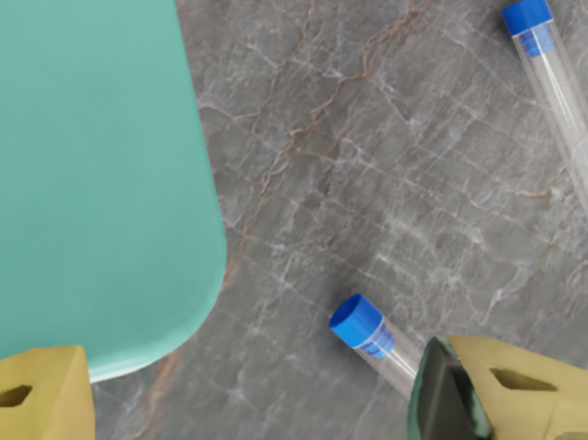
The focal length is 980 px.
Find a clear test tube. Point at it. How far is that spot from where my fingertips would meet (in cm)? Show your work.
Where the fingertips would meet: pixel (253, 377), depth ≈ 10.5 cm
Clear test tube: pixel (385, 358), depth ≈ 31.5 cm
Forward = object depth - fingertip depth = 31.5 - 10.5 = 21.0 cm
Right of the fingertips ≈ 5.2 cm
Down from the fingertips ≈ 2.4 cm
Straight-line distance = √(forward² + right² + down²) = √(21.0² + 5.2² + 2.4²) = 21.8 cm
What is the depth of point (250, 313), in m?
0.32
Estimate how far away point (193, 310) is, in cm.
15.9
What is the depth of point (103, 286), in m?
0.16
